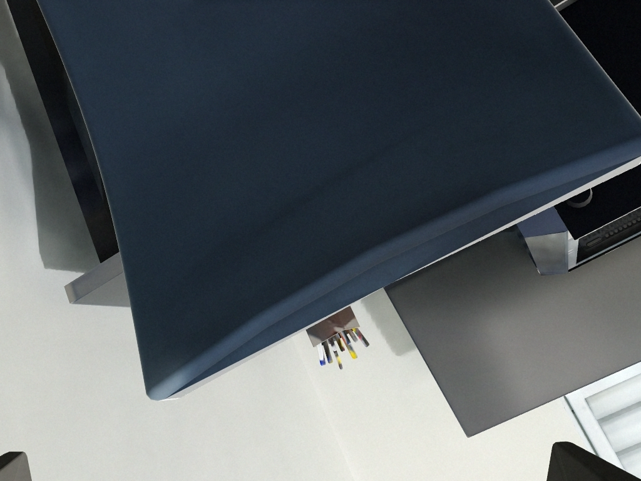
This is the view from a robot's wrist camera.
The surface at (510, 213) lies to the gripper's right.
Seen from the camera, the surface at (583, 168) lies at a depth of 0.493 m.
Relative to the end effector, the surface at (439, 175) falls on the right.
The left/right displacement of the surface at (583, 168) relative to the tool tip is 0.218 m right.
